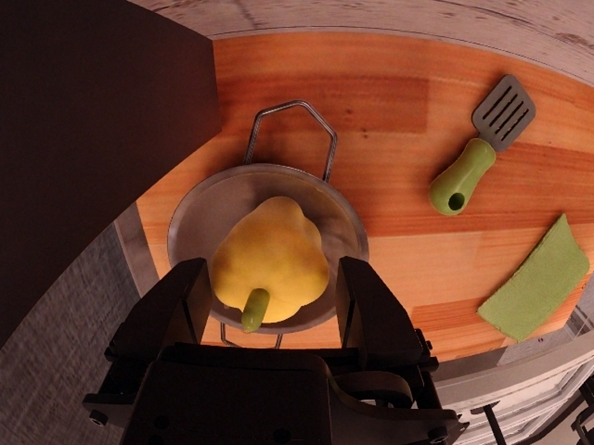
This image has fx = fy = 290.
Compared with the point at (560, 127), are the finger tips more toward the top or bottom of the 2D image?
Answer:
Bottom.
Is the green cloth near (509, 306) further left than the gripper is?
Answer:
No.
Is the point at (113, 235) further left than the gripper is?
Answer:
Yes.
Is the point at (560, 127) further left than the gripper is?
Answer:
No.
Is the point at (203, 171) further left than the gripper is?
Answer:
Yes.
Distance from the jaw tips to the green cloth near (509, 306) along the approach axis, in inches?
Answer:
1.7 inches.
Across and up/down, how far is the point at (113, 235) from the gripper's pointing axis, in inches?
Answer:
Left: 4.5 inches; down: 0.5 inches.
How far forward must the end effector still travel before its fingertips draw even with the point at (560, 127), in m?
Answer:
0.051 meters.
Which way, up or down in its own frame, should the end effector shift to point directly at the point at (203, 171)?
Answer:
Up.
